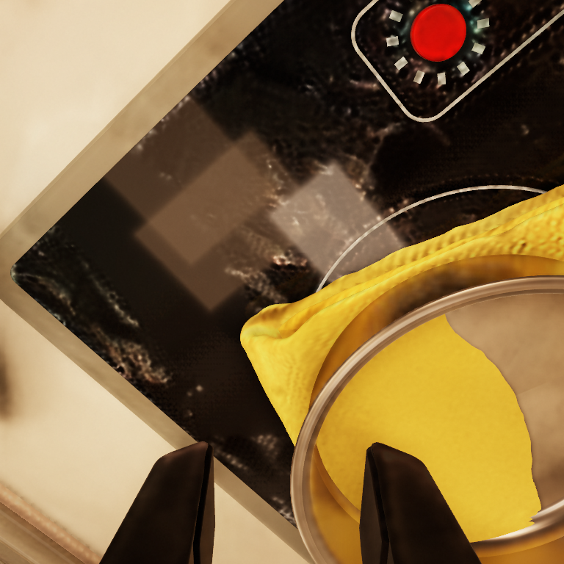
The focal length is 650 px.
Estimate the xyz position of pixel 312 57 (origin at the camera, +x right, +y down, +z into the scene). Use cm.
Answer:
(0.7, -4.8, 14.0)

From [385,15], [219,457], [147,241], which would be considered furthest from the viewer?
[219,457]

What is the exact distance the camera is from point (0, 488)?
0.19 metres

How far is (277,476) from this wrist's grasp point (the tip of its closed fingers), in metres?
0.05

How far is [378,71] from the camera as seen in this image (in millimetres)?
141

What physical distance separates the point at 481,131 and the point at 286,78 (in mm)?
45

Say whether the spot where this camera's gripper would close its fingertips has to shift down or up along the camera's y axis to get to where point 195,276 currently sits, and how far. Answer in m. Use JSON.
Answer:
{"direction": "up", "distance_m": 0.044}

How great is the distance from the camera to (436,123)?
0.476 ft

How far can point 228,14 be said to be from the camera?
0.14m

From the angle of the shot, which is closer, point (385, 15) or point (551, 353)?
point (385, 15)

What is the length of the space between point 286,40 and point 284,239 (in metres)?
0.04

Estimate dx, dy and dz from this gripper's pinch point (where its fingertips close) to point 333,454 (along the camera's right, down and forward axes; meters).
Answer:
(0.013, 0.003, 0.033)

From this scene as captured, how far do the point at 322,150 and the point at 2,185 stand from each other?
0.08m

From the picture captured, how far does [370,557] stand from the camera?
119mm

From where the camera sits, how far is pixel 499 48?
139 millimetres

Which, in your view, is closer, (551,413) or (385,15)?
(385,15)

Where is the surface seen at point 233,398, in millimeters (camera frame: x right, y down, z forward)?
(-13, 31, 174)

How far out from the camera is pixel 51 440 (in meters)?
0.18

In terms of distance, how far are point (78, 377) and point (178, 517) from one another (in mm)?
79

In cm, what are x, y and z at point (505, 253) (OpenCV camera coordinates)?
(5.1, -0.7, 14.9)

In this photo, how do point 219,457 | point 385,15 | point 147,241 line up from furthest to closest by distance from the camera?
point 219,457
point 147,241
point 385,15

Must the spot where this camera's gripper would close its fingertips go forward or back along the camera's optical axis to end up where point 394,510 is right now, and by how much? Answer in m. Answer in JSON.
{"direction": "back", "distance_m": 0.026}

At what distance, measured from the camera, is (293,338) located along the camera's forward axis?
147mm

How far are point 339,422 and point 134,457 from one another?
0.06 m

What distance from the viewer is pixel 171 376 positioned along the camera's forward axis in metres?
0.17

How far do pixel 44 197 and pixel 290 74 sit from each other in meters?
0.06

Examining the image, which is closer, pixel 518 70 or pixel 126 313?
pixel 518 70
